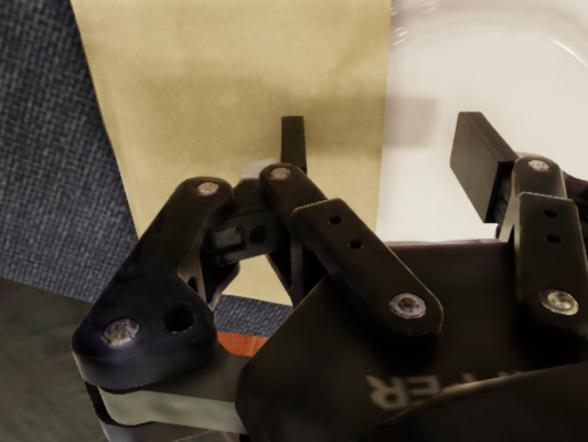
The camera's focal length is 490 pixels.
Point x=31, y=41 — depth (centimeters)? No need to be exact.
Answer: Roughly 17 centimetres
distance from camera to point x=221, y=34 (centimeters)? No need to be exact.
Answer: Roughly 16 centimetres
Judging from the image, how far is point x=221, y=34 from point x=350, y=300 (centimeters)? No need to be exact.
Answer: Roughly 11 centimetres
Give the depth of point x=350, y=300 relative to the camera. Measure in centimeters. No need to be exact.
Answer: Roughly 9 centimetres
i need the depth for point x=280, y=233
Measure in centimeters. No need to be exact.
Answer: Roughly 13 centimetres
